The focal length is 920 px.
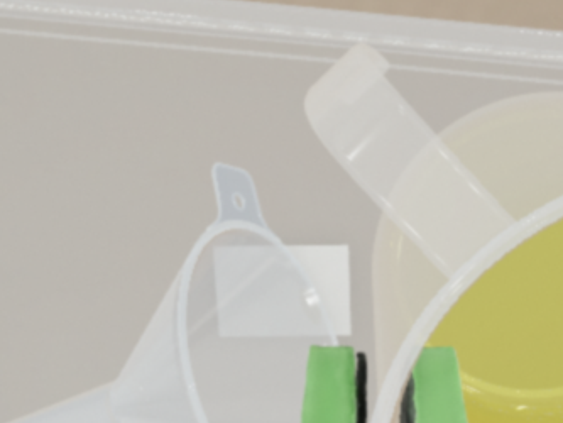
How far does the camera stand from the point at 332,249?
34.2 centimetres

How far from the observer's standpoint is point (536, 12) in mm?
320

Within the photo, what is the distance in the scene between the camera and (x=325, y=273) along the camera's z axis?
34.5cm

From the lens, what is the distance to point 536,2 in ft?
1.049

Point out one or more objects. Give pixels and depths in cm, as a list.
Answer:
- clear plastic funnel (168, 393): 27.6 cm

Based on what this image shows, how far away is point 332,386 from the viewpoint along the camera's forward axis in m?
0.130

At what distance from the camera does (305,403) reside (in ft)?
0.418

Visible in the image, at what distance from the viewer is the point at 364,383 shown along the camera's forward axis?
0.131 metres

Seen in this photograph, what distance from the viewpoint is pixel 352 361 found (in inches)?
5.38
